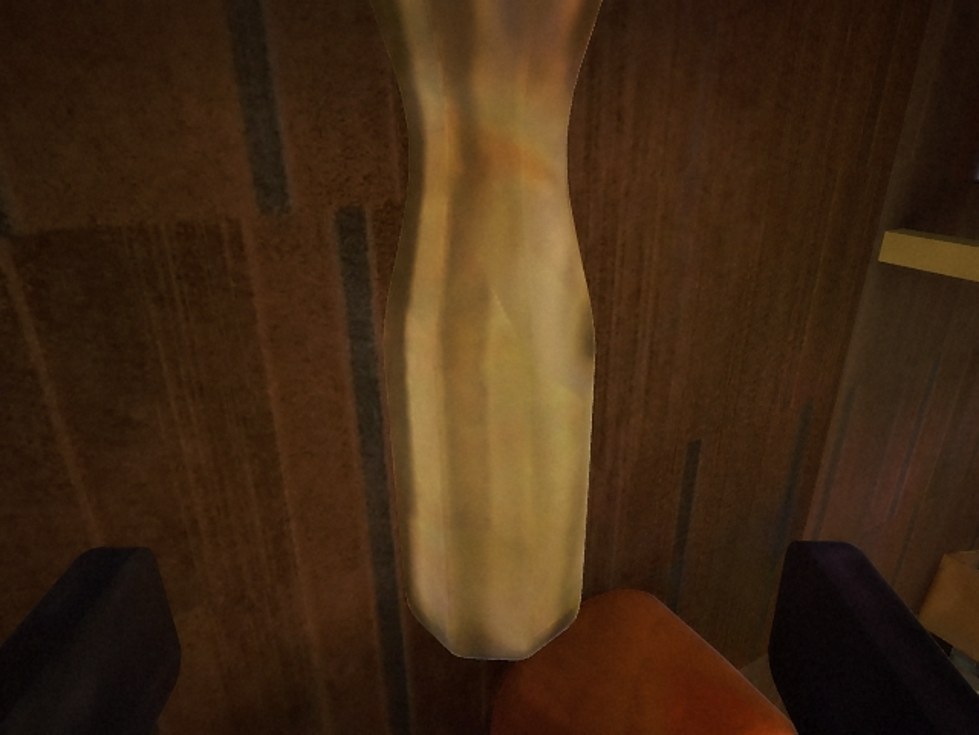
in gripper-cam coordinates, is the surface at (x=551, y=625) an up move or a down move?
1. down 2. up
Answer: 1.
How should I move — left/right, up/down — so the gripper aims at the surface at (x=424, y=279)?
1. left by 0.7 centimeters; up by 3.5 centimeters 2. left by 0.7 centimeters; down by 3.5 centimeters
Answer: 1.
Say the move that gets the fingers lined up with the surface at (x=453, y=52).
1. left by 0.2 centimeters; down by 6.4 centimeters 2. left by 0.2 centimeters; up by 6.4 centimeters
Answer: 2.
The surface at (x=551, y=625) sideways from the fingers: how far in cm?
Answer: right by 1.3 centimeters
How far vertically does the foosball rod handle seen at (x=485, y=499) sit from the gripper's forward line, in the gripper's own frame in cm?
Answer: up by 0.1 centimeters
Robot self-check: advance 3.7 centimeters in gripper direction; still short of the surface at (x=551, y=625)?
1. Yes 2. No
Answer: 2.
